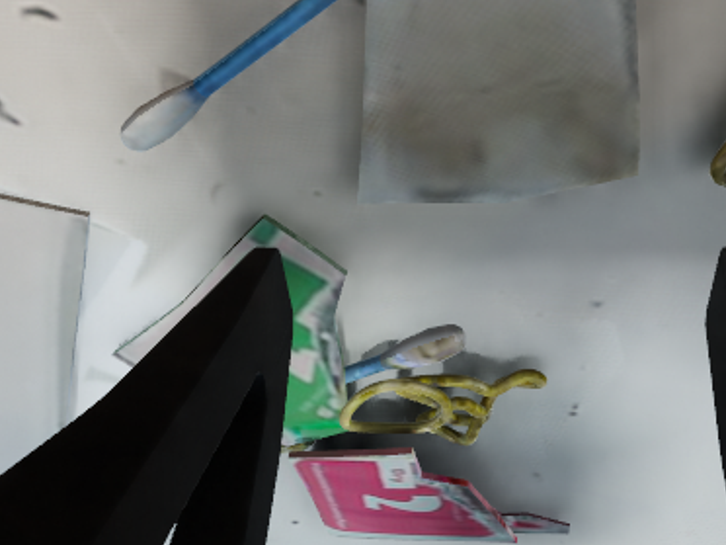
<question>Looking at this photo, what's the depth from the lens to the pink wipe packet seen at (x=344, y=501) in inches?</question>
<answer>The range from the camera to the pink wipe packet seen at (x=344, y=501) is 7 inches.</answer>
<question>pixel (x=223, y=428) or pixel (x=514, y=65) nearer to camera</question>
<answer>Between pixel (x=223, y=428) and pixel (x=514, y=65), the one that comes first in depth is pixel (x=223, y=428).</answer>
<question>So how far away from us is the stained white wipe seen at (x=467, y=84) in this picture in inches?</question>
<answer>The distance between the lens and the stained white wipe seen at (x=467, y=84) is 5 inches.</answer>
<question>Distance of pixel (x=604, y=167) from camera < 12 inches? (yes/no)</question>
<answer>yes</answer>
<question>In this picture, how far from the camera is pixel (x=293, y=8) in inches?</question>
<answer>From the lens, pixel (x=293, y=8) is about 5 inches away.</answer>
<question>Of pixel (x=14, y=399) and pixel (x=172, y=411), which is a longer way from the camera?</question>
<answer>Of pixel (x=14, y=399) and pixel (x=172, y=411), the one farther from the camera is pixel (x=14, y=399).</answer>
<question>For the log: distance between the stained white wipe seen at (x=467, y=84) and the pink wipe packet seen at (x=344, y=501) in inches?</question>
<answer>The segment joining the stained white wipe seen at (x=467, y=84) and the pink wipe packet seen at (x=344, y=501) has a length of 4 inches.</answer>
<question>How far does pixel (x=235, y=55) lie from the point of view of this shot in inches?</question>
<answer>Pixel (x=235, y=55) appears at a camera distance of 5 inches.</answer>
